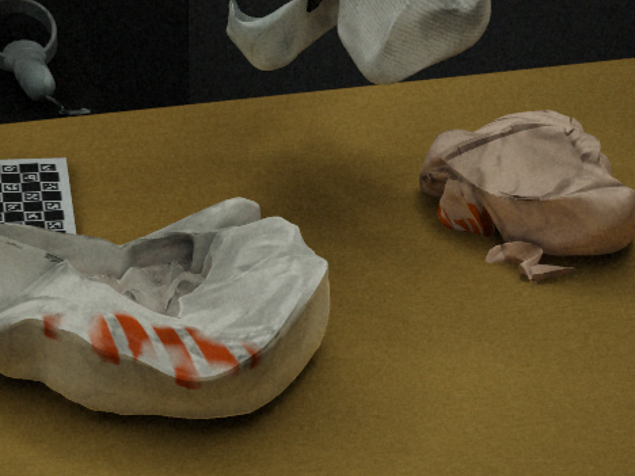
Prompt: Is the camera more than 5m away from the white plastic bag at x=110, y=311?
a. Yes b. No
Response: b. No

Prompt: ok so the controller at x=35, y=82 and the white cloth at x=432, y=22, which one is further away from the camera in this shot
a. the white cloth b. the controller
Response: b. the controller

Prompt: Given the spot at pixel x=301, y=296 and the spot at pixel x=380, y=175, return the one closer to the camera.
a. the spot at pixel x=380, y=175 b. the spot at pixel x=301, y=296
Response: b. the spot at pixel x=301, y=296

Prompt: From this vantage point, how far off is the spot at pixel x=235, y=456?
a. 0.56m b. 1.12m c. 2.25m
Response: c. 2.25m

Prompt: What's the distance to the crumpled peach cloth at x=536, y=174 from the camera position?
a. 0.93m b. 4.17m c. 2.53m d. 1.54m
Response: c. 2.53m

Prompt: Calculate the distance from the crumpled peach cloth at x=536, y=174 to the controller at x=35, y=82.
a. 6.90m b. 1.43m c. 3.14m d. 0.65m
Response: d. 0.65m

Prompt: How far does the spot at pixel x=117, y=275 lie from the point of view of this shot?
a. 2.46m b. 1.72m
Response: a. 2.46m

